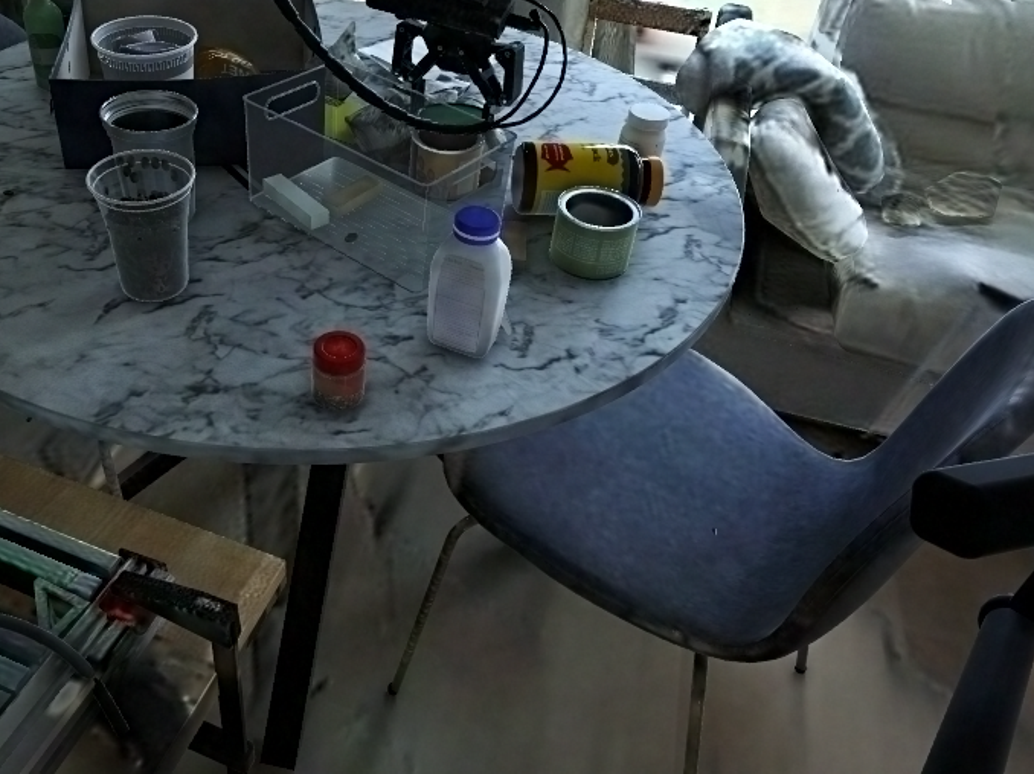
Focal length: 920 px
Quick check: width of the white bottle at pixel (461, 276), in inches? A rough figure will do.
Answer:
3 inches
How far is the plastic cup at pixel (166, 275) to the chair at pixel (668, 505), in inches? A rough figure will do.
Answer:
27 inches
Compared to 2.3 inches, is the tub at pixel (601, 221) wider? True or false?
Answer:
true
